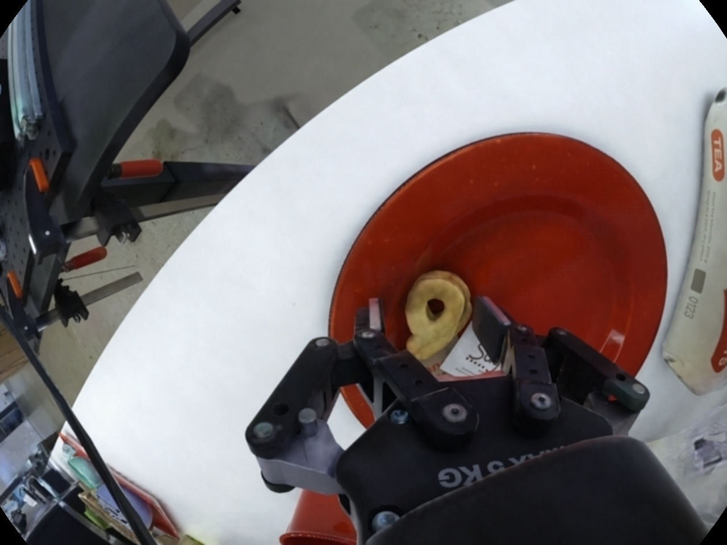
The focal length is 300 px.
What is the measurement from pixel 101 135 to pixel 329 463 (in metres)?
0.254

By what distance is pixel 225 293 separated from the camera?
0.200 metres

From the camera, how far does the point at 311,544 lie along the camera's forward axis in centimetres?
21.6

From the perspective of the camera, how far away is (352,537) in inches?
7.21

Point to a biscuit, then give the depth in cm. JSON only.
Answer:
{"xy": [436, 330], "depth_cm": 17.1}

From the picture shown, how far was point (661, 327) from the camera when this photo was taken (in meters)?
0.171

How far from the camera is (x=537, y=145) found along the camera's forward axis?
13.0 cm

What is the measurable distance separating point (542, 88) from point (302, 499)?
0.384 metres

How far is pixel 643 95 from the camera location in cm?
12.0

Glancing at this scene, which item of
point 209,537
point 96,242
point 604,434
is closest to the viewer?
point 604,434

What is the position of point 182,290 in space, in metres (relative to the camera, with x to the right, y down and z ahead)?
(-0.142, 0.014, 0.204)

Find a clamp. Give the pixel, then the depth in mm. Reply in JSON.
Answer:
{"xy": [110, 209], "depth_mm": 215}

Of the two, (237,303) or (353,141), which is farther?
(237,303)

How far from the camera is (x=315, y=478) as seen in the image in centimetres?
6.5

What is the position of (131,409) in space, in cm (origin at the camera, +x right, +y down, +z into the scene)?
(-30.1, 17.8, 27.5)

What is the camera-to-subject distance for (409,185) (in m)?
0.144

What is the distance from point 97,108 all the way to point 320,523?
38.4 centimetres

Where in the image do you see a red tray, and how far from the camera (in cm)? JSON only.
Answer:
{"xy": [161, 525], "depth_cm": 44.8}

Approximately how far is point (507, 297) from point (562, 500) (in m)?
0.166
